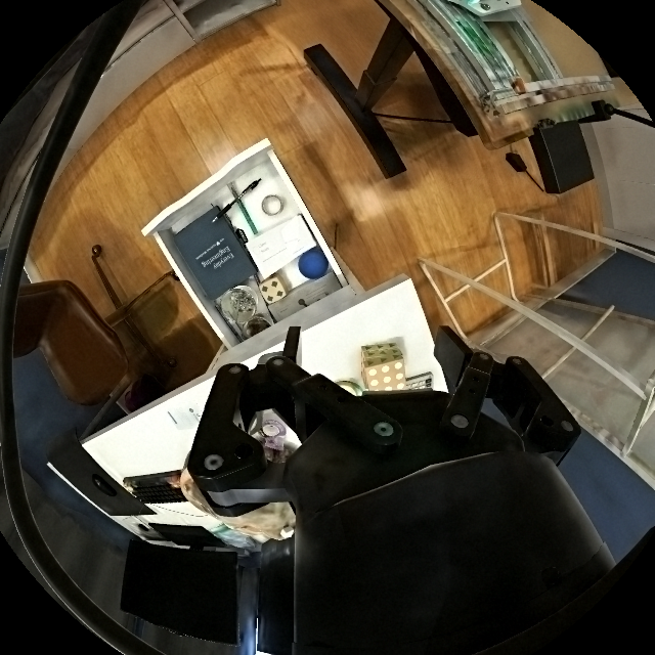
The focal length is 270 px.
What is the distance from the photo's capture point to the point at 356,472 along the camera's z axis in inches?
2.53

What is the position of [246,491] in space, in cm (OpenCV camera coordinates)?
(-2.4, 4.8, 6.5)

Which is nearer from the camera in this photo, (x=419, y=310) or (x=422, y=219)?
(x=419, y=310)

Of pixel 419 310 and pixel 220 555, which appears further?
pixel 220 555

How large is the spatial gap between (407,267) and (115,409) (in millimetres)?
1793

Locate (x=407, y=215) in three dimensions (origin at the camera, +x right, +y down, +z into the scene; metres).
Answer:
(0.340, -0.475, 1.023)

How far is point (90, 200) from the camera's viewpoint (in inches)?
33.10

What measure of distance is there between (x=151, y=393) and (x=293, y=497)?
147.0cm

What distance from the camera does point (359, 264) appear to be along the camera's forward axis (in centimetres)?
110.2

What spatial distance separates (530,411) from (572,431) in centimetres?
3.2

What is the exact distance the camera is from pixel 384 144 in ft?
2.53

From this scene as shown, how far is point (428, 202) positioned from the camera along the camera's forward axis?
100.1 centimetres

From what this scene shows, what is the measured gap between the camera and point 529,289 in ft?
3.93

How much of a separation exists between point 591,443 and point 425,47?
1.13m

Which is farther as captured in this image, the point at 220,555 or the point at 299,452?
the point at 220,555

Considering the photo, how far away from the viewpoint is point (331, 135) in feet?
2.85

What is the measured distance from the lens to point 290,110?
809 millimetres
